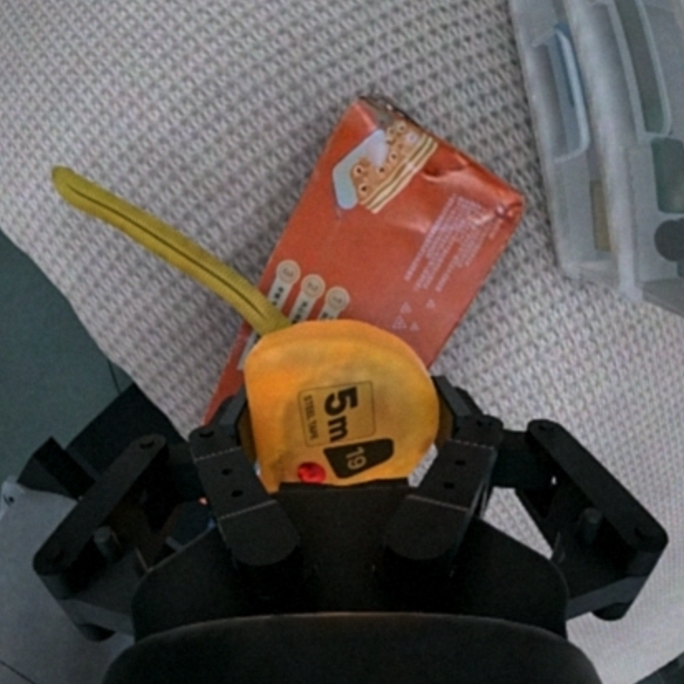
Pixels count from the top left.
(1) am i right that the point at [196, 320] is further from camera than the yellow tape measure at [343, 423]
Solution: Yep.
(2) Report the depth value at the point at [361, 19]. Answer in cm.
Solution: Its depth is about 17.0 centimetres.
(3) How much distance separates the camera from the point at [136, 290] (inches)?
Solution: Around 8.5 inches.
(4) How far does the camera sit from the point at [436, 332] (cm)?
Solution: It's 17.1 centimetres away.
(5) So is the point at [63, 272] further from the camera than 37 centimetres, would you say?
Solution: Nope.
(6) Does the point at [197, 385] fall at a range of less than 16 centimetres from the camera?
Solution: Nope.
